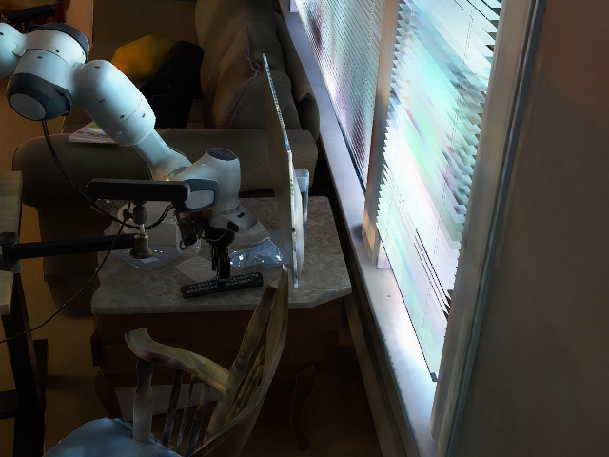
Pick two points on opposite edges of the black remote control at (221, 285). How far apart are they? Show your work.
True size ~ 20.9 cm
Opposite edges: (180, 292), (263, 278)
Size in pixels = sqrt((263 - 180)**2 + (292 - 278)**2) = 84 px
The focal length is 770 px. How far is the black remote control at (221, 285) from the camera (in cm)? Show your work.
Depth = focal length * true size / size in pixels = 770 * 20.9 / 84 = 191.6 cm
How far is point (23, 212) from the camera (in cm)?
329.7
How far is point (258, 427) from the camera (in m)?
2.298
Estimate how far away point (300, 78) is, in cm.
282.9
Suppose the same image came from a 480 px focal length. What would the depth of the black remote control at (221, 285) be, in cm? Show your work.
Depth = focal length * true size / size in pixels = 480 * 20.9 / 84 = 119.4 cm
